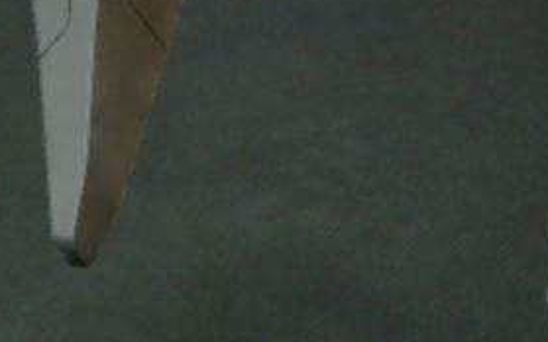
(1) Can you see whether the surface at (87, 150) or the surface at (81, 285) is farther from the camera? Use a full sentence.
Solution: Measured from the camera, the farther of the surface at (87, 150) and the surface at (81, 285) is the surface at (81, 285).
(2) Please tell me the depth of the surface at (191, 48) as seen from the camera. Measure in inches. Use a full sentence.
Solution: From where the picture was taken, the surface at (191, 48) is about 39.3in away.
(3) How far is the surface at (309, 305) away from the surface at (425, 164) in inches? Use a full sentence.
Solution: The real-world distance between the surface at (309, 305) and the surface at (425, 164) is approximately 2.4in.
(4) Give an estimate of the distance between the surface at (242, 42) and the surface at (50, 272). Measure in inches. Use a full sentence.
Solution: Between the surface at (242, 42) and the surface at (50, 272), the distance is 4.1in.
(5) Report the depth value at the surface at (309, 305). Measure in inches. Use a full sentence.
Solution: Looking through the camera, the surface at (309, 305) is about 35.3in away.
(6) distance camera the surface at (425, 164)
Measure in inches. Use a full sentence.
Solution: In camera coordinates, the surface at (425, 164) has a depth of 37.0in.
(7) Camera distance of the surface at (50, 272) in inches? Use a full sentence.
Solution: From the viewpoint of this photo, the surface at (50, 272) is 36.3in away.
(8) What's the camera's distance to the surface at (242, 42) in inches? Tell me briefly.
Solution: The depth at the surface at (242, 42) is 39.3in.
